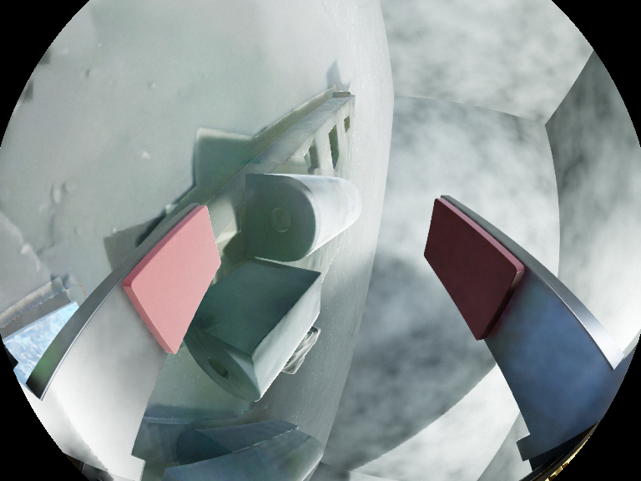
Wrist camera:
### What is the vertical displacement of the grey-green block seen at 261,306 from the gripper axis in the gripper's frame? Reply in plain English.
For the arm to point straight at the grey-green block seen at 261,306, its up/down shift in the gripper's own frame is 21.3 cm down.

### How far does the grey-green block seen at 261,306 sit to either side of the jaws? Reply in plain English.
The lateral shift required before the jaws line up with the grey-green block seen at 261,306 is 8.5 cm to the left.

### how far left-right is the point at 280,305 relative to the hand
Reply in plain English.
Measured left/right from the fingertips, the point at 280,305 sits 5.7 cm to the left.

### For the fingers to point straight at the point at 221,283, how much horizontal and vertical travel is needed? Reply in plain English.
Lining the jaws up with the point at 221,283 requires a translation of 17.2 cm to the left and 22.0 cm down.

### Give the distance from the end effector fingertips to the point at 239,190. Reply in plain English.
The gap between the jaw tips and the point at 239,190 is about 44.8 cm.

### If I want the jaws centered on the point at 280,305 vertically in the wrist view, how far up or down do I go? Reply in plain English.
In the wrist view, the vertical jog that puts the tool tip in line with the point at 280,305 is 21.3 cm down.

### So how far away from us is the grey-green block seen at 261,306 in this picture? Reply in plain English.
Relative to the camera, the grey-green block seen at 261,306 sits at a depth of 32.8 cm.

